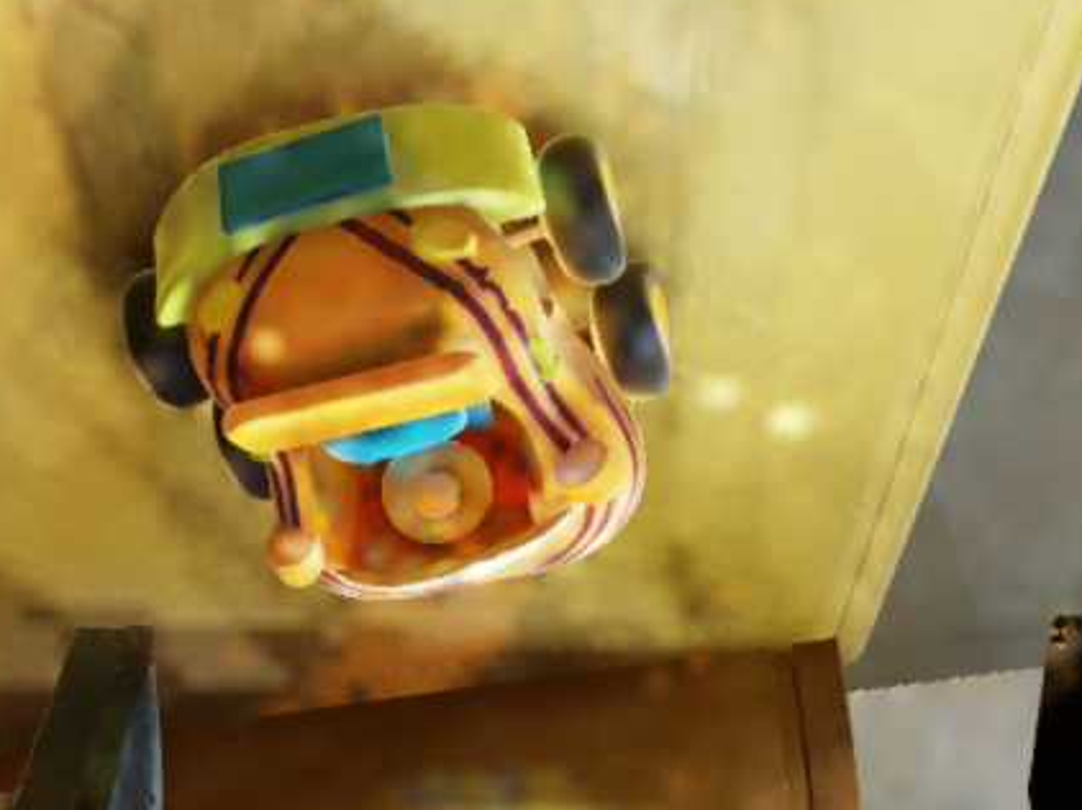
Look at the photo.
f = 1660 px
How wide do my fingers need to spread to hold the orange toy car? 4.2 inches
